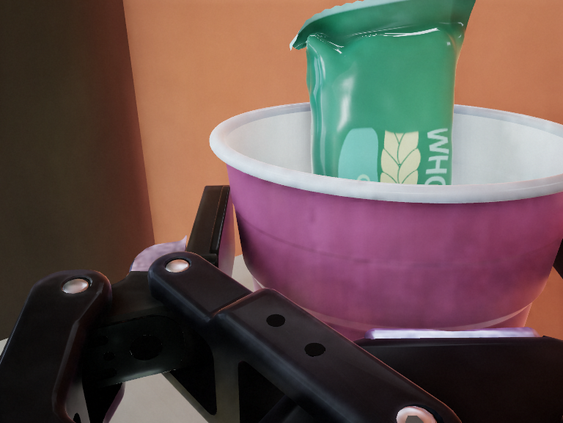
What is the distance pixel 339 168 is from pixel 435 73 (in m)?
0.037

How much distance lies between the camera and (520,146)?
0.166m

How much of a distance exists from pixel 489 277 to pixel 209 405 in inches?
2.39

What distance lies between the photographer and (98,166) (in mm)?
515

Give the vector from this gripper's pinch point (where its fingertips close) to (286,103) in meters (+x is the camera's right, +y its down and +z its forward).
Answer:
(-0.026, -0.059, 0.173)

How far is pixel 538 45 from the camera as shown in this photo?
21.4 cm

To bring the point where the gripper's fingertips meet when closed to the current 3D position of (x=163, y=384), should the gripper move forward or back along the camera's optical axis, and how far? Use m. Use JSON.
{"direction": "forward", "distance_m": 0.090}

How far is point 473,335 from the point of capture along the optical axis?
0.099 meters

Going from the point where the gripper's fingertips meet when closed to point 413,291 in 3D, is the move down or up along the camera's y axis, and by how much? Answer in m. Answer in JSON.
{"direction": "down", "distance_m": 0.021}

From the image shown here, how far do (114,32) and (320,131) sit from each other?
374 millimetres

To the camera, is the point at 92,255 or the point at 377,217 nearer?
the point at 377,217

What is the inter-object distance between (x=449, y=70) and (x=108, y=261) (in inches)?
18.05

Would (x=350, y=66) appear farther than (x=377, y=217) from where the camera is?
Yes

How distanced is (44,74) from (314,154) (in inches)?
14.38

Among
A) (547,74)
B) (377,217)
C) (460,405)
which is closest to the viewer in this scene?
(460,405)

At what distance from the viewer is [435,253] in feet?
0.368

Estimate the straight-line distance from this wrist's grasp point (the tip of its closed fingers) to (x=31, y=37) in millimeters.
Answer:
370

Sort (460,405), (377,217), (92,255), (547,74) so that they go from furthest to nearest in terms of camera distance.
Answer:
(92,255), (547,74), (377,217), (460,405)

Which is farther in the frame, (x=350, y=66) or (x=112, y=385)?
(x=350, y=66)

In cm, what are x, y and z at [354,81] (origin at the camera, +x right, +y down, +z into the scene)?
(2.0, -3.5, 15.8)

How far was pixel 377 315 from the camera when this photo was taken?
0.121 metres

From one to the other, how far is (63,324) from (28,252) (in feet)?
1.466

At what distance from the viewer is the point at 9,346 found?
0.302 feet

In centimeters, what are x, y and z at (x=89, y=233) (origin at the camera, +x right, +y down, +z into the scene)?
(-17.6, 2.0, 53.5)

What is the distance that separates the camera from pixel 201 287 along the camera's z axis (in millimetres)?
106

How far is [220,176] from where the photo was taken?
17.13 inches

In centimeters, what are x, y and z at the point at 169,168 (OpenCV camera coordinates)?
(-9.6, -3.7, 50.2)
